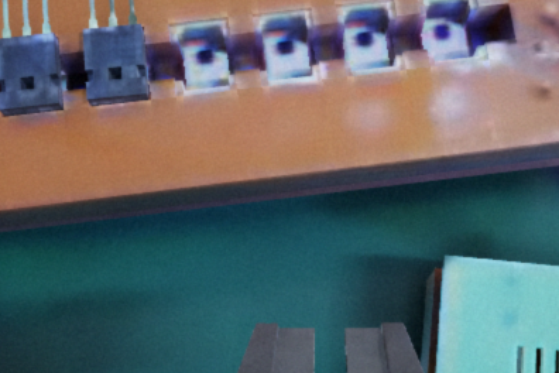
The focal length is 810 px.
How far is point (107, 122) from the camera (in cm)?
22.0
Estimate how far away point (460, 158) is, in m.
0.226
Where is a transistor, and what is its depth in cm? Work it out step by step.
Pixel: (124, 47)
Edge pixels: (83, 43), (143, 38)
Span in pixels = √((143 − 83)² + (43 − 38)²) = 60 px
Actual span ≈ 1.6 cm
Depth = focal length × actual span / span in pixels = 810 × 1.6 / 60 = 21.6 cm
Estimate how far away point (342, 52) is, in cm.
24.1
